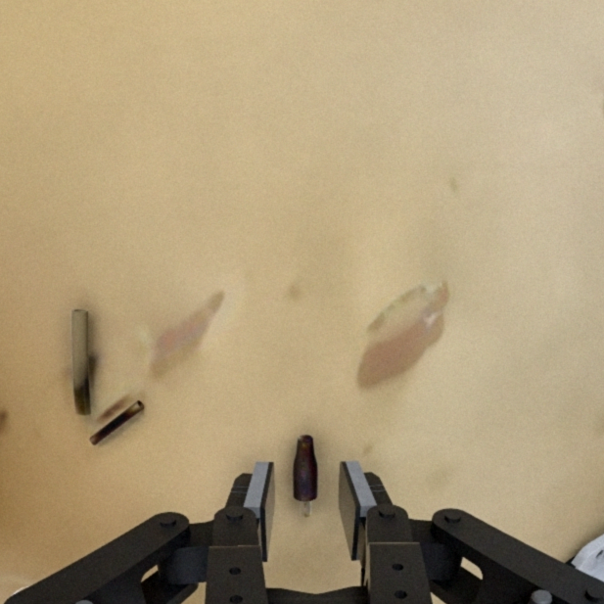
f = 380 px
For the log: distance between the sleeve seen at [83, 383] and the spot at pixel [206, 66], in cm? Around 13.4 cm.
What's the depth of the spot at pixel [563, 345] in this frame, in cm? Around 16.4 cm.
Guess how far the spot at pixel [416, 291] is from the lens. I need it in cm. Around 15.0 cm.
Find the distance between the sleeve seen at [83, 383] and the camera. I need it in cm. Around 13.2 cm.
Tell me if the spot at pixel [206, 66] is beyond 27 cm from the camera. No.
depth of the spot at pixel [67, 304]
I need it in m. Around 0.133 m.
